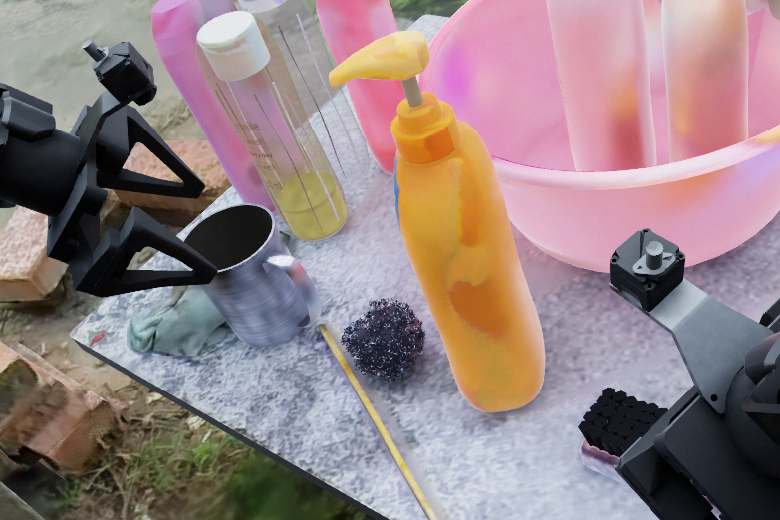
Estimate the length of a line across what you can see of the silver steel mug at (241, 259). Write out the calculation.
True size ≈ 12.0 cm
Endpoints: (214, 212), (288, 339)
Apparent size = √((288 - 214)² + (339 - 212)²) = 147 px
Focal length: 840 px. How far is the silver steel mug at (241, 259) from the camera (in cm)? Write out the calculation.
Depth = focal length × true size / apparent size = 840 × 12.0 / 147 = 68.6 cm
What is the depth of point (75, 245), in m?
0.55
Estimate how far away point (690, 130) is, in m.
0.62
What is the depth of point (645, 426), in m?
0.54
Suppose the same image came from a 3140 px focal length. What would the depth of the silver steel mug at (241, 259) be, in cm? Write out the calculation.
Depth = focal length × true size / apparent size = 3140 × 12.0 / 147 = 256.3 cm
